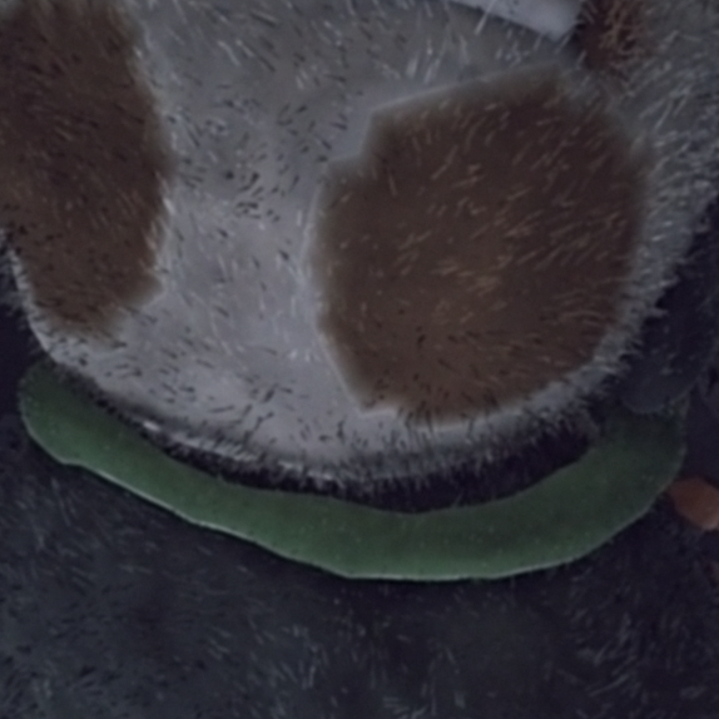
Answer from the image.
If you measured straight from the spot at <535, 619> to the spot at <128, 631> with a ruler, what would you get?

As the crow flies, the spot at <535, 619> to the spot at <128, 631> is 28 millimeters.

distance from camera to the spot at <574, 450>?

Measured from the camera, the spot at <574, 450> is 73 millimeters away.

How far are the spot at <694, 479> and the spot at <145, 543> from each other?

The straight-line distance between the spot at <694, 479> and the spot at <145, 543> is 356 millimeters.

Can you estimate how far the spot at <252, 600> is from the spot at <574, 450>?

The vector from the spot at <574, 450> to the spot at <252, 600> has a length of 28 millimeters.

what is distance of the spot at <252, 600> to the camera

The z-distance from the camera to the spot at <252, 600> is 60 millimeters.

